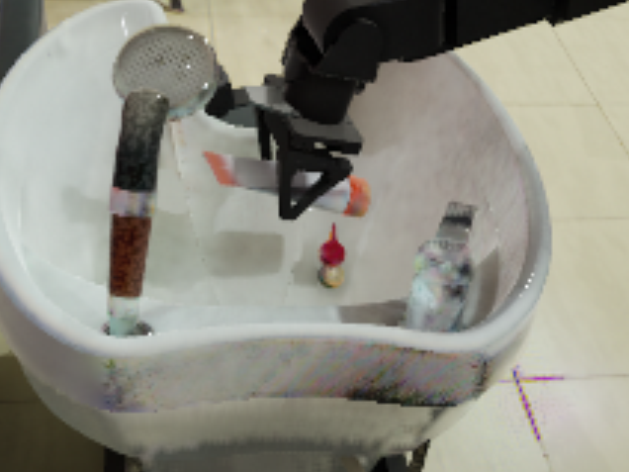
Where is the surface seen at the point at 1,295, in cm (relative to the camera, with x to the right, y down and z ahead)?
(-22.5, 4.3, 77.6)

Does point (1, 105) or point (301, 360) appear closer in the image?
point (301, 360)

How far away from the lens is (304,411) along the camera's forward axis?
31.94 inches

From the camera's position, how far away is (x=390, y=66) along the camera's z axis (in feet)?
3.801

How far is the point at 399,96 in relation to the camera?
1.150 m

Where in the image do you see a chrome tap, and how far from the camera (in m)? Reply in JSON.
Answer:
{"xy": [455, 250], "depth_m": 0.770}

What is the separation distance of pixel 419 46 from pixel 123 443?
40.3 cm

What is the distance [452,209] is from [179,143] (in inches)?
15.42

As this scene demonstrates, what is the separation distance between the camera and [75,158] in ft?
3.541

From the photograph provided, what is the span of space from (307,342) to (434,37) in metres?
0.306

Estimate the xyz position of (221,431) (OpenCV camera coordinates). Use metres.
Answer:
(-0.072, 0.150, 0.822)

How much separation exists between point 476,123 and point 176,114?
0.389m

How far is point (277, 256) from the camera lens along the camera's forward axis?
113.1 centimetres

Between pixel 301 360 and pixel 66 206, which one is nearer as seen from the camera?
pixel 301 360

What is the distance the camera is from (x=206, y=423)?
80.6 cm

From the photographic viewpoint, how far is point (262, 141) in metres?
0.985

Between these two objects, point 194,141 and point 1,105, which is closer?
point 1,105

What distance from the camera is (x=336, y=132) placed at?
3.026ft
